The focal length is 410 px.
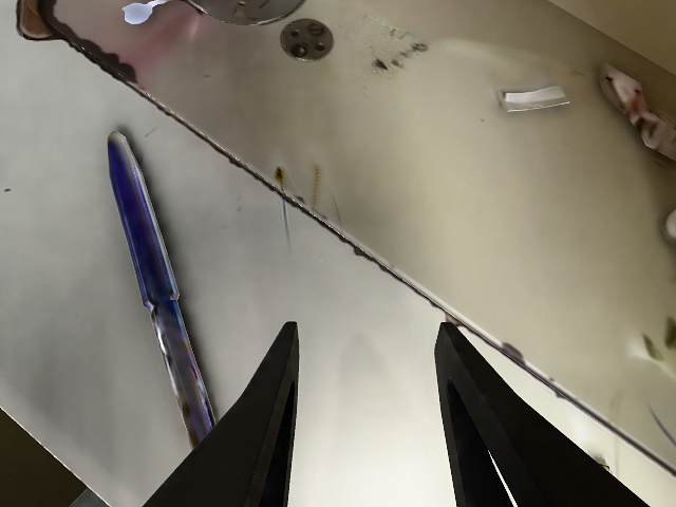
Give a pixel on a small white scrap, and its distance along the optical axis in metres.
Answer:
[529,100], 0.193 metres

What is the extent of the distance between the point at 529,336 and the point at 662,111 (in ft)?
0.449

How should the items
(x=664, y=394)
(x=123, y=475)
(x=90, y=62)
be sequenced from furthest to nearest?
(x=90, y=62) > (x=664, y=394) > (x=123, y=475)

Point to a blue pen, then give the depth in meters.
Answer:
[132,209], 0.154 meters

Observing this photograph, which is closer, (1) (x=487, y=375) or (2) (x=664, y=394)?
(1) (x=487, y=375)

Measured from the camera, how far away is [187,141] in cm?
17.9

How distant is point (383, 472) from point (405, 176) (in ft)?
0.383

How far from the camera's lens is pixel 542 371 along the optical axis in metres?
0.158

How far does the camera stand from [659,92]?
8.05 inches

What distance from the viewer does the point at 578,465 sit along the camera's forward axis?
0.068 meters

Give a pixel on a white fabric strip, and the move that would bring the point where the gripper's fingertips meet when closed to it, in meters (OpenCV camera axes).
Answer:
(138, 14), offset (-0.095, -0.128, 0.058)

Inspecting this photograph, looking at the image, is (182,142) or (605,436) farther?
(182,142)

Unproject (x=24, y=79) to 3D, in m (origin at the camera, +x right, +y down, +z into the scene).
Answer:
(-0.139, -0.077, 0.183)

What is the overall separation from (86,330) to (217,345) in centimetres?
4.8

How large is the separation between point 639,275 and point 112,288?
21.4 centimetres

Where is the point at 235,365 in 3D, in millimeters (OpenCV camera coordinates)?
(-38, 41, 152)

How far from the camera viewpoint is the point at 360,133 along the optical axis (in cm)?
18.5

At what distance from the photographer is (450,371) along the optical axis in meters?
0.106

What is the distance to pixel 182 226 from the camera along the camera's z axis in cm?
16.7

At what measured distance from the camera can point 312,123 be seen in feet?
0.608

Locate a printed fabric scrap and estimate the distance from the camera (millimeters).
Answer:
(661, 135), 187 millimeters
